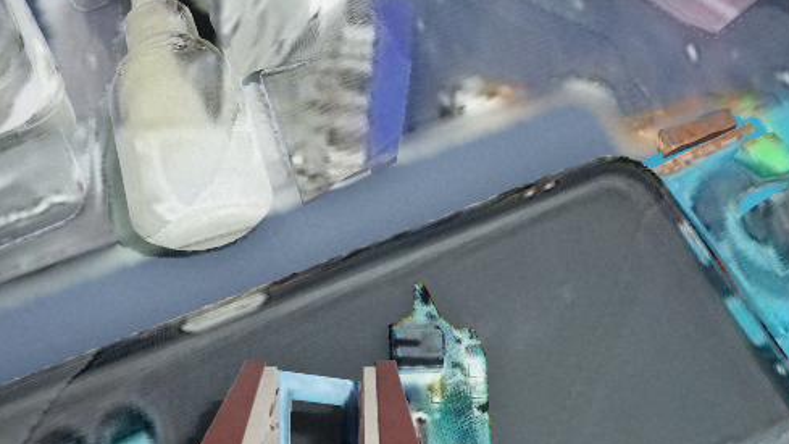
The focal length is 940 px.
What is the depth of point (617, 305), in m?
0.202
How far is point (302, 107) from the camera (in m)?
0.238
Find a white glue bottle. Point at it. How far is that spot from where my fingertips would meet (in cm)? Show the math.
Where the fingertips would meet: pixel (320, 425), depth: about 16.5 cm
White glue bottle: pixel (175, 120), depth: about 20.4 cm
Ahead = object depth - fingertip depth = 20.4 - 16.5 = 3.9 cm
Right of the fingertips: about -3.3 cm
Down from the fingertips: about -5.8 cm
Total distance = sqrt(ahead^2 + right^2 + down^2) = sqrt(3.9^2 + (-3.3)^2 + (-5.8)^2) = 7.7 cm
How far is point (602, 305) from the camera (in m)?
0.202
